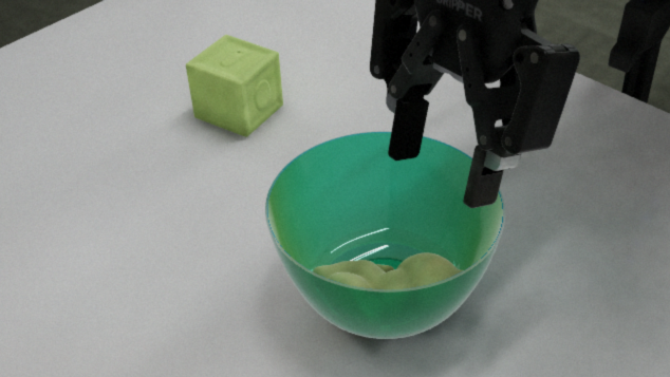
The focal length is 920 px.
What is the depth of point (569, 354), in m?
0.601
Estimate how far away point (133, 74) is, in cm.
81.8
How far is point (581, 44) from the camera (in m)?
2.246
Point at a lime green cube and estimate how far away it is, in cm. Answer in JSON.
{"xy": [243, 97], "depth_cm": 72.9}
